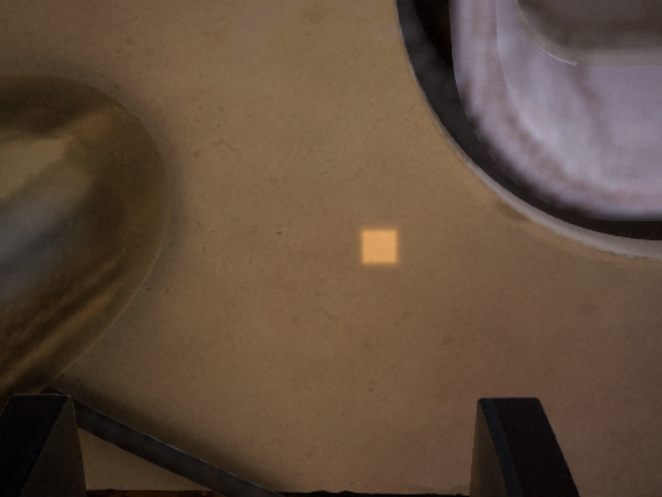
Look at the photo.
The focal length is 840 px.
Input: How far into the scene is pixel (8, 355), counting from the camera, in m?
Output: The distance from the camera to pixel (8, 355) is 0.179 metres.
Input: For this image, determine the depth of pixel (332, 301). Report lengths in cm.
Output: The camera is separated from pixel (332, 301) by 30.3 centimetres.
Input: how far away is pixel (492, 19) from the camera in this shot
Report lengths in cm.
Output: Pixel (492, 19) is at a depth of 29.4 centimetres.
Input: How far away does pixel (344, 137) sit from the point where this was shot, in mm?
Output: The depth of pixel (344, 137) is 282 millimetres.
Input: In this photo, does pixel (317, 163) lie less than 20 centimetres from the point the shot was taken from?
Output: No
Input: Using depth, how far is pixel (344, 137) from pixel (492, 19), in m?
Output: Taking depth into account, pixel (344, 137) and pixel (492, 19) are 0.068 metres apart.
